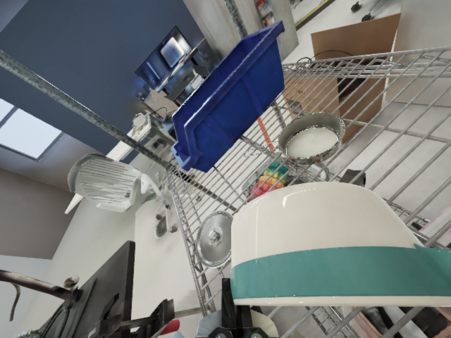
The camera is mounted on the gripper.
Gripper needs to go left or right to reach the blue plastic bin near (212, 101)? left
What would it take, sideways and vertically, for the arm to point at the small silver saucepan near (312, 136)? right by 15.3 centimetres / up by 15.8 centimetres
how far in front of the tool tip is the blue plastic bin near (212, 101), along the approach 17.1 centimetres
Say the depth of the small silver saucepan. 26.6 centimetres
My camera shows the blue plastic bin near (212, 101); should I move up or down in this frame to point straight at it? up
